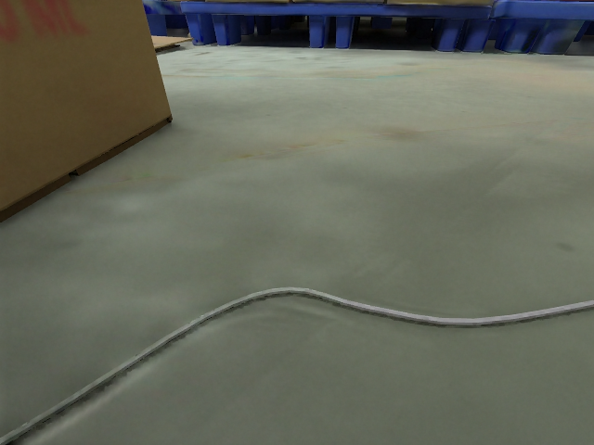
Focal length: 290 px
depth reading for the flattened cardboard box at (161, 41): 96.8 cm
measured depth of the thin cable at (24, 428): 9.8 cm
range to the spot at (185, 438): 9.9 cm
